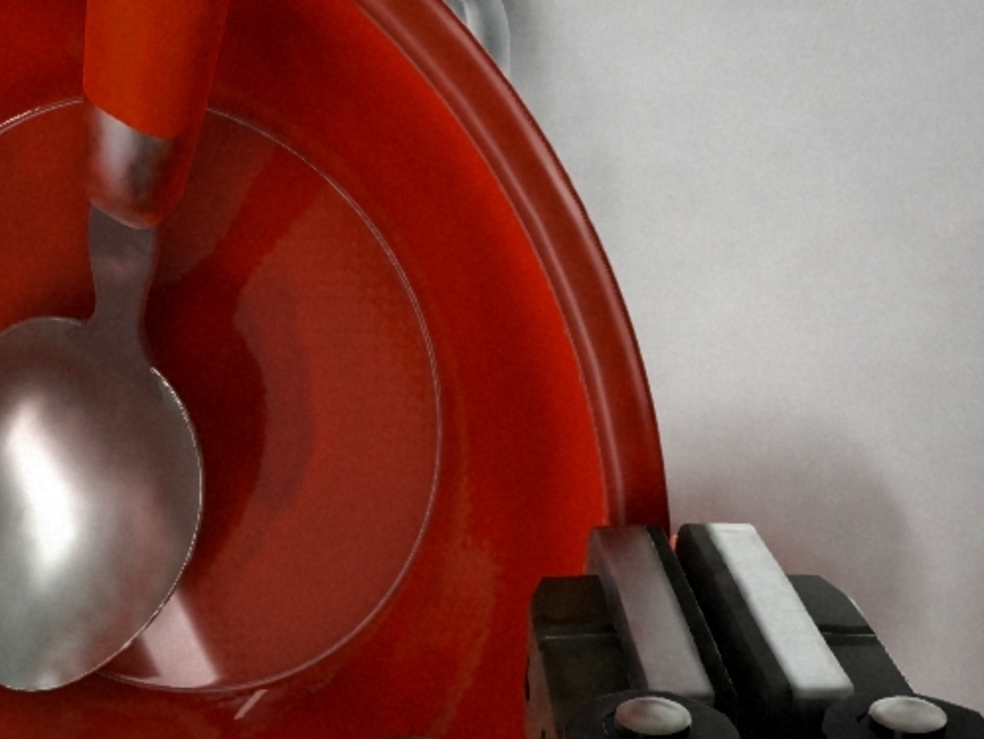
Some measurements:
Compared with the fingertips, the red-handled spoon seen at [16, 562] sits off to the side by eight centimetres to the left.
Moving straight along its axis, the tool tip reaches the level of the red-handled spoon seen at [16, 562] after eight centimetres.
